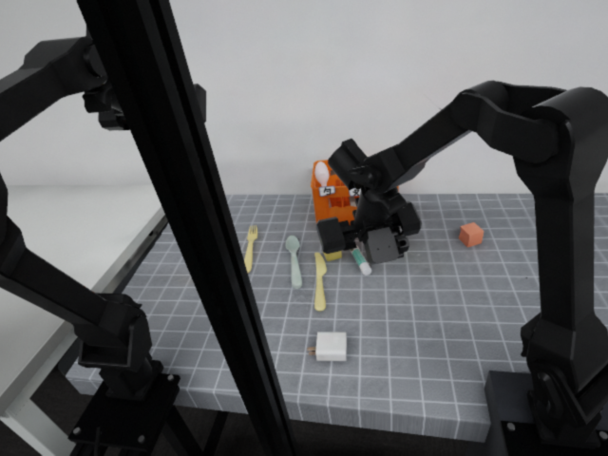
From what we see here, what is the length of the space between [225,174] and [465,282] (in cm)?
69.1

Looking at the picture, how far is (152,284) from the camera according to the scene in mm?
874

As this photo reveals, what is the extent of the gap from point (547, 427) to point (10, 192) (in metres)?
1.508

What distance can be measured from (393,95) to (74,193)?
97.9cm

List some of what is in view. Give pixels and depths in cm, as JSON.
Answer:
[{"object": "green spoon", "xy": [295, 274], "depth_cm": 83.3}, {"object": "yellow knife", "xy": [320, 269], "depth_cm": 84.0}, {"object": "white charger plug", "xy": [333, 351], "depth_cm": 64.7}]

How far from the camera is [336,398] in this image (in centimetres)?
61.0

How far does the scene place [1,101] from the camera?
0.381 metres

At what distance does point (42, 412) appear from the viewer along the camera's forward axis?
74.8 cm

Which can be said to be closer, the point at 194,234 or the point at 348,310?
the point at 194,234

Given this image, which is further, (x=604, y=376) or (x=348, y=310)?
(x=348, y=310)

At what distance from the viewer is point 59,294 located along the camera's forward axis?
1.474ft

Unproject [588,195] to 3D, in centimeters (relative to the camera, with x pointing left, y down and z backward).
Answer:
(-26.1, -3.0, -35.7)

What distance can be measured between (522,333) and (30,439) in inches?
34.11

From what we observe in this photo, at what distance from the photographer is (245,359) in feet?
1.122

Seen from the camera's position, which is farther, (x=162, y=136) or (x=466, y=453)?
(x=466, y=453)

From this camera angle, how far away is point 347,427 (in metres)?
1.291

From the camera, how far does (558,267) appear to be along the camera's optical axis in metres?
0.383

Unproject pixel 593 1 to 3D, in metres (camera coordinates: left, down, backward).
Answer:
(-0.532, -0.416, -0.714)
